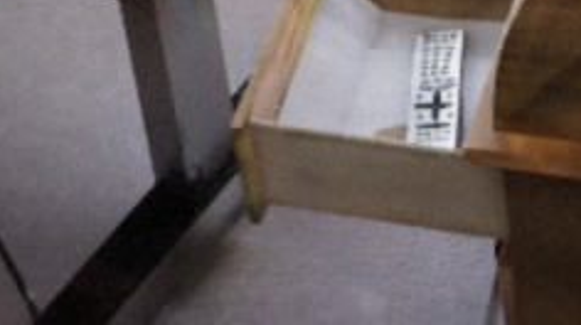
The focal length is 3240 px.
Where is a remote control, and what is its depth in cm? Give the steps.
Pixel: (444, 114)
Opposite edges: (411, 87), (462, 89)
Size in the image = √((462 - 411)² + (89 - 87)²) = 51 px
True size ≈ 5.3 cm
Depth = focal length × true size / size in the image = 3240 × 5.3 / 51 = 336.7 cm
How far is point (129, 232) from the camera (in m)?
3.832
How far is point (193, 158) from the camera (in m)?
3.832
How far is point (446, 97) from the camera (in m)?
3.232
